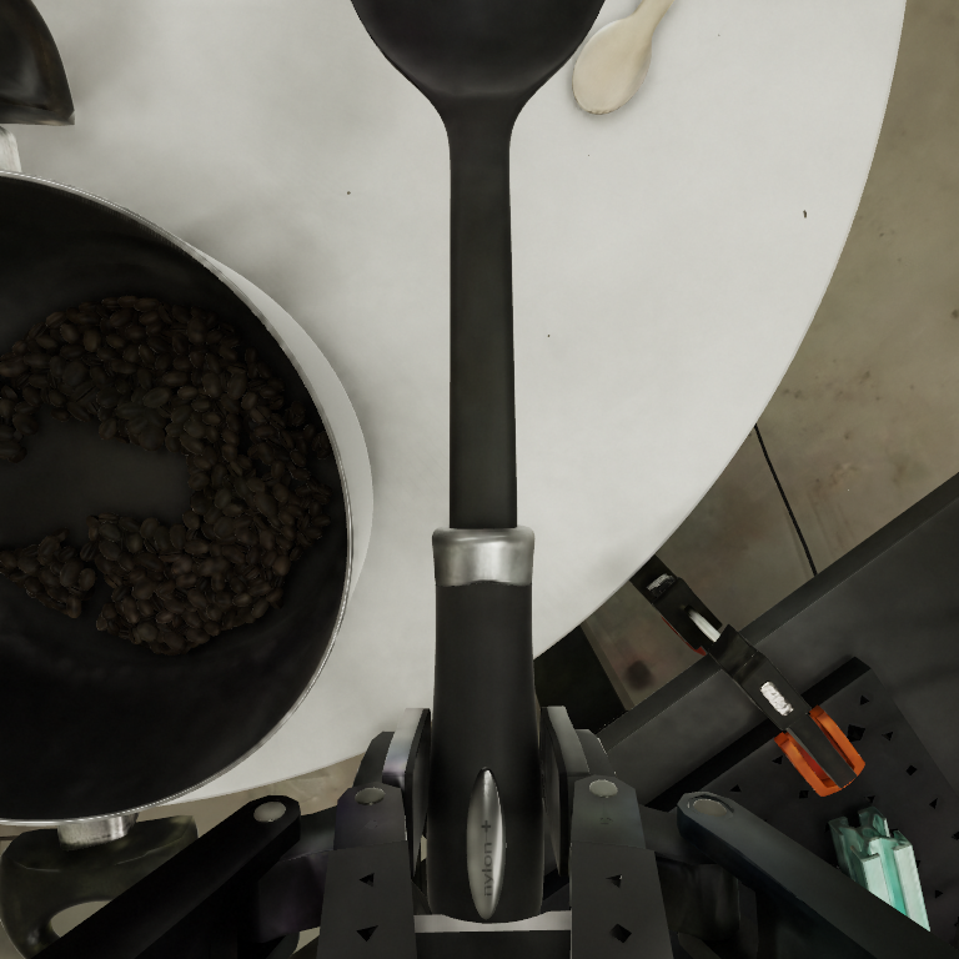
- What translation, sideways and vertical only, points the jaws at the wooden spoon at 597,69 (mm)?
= right: 57 / up: 267
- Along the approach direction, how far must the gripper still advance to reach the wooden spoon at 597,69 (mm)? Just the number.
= 140
